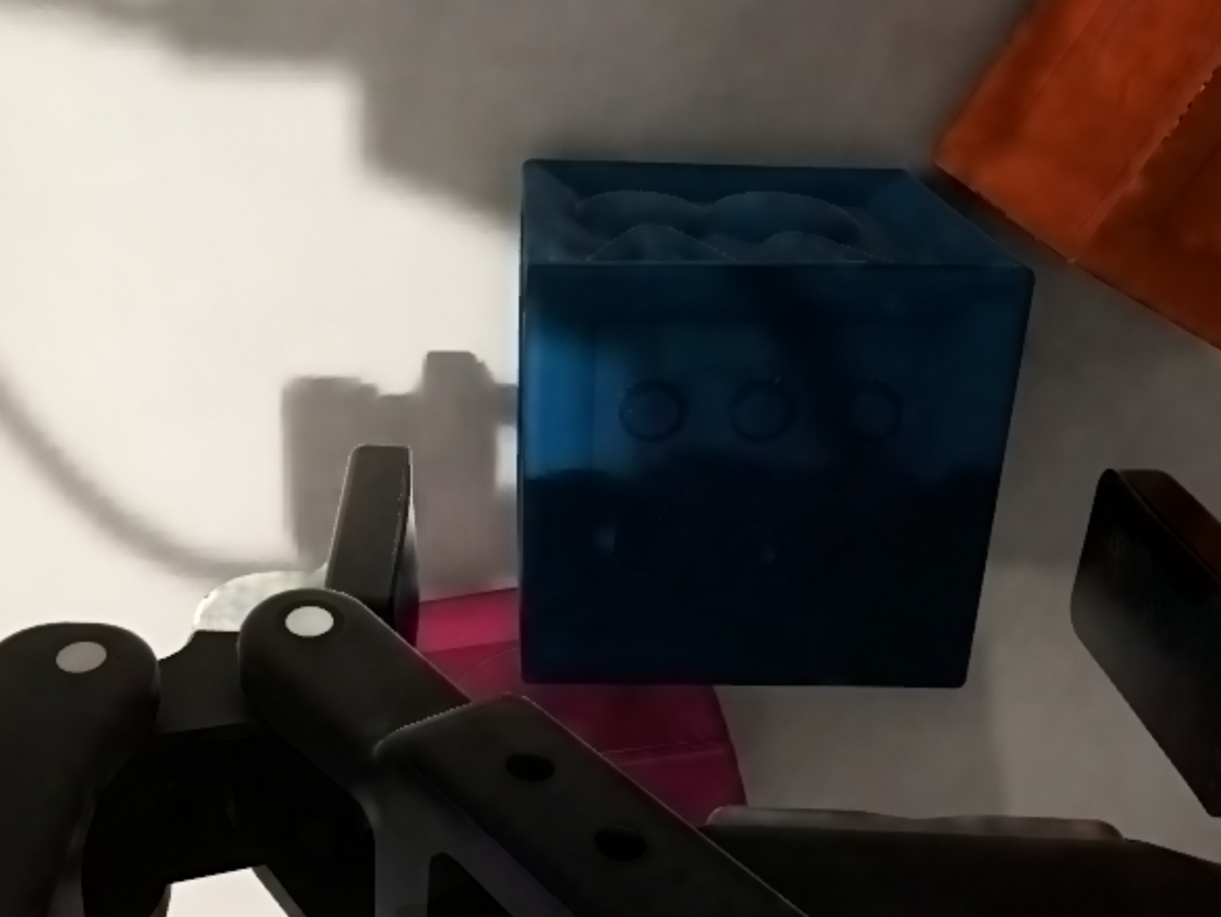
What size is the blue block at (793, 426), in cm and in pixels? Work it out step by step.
Physical span ≈ 5.5 cm
Opposite edges: (517, 420), (1008, 432)
Span in pixels = √((1008 - 517)² + (432 - 420)²) = 491 px
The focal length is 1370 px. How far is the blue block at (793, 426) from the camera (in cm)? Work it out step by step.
Depth = focal length · physical span / span in pixels = 1370 · 5.5 / 491 = 15.3 cm
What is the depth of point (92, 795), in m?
0.101
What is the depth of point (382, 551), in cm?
13.4
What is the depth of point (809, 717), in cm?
23.3
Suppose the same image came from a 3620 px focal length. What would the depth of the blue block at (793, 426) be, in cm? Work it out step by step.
Depth = focal length · physical span / span in pixels = 3620 · 5.5 / 491 = 40.5 cm
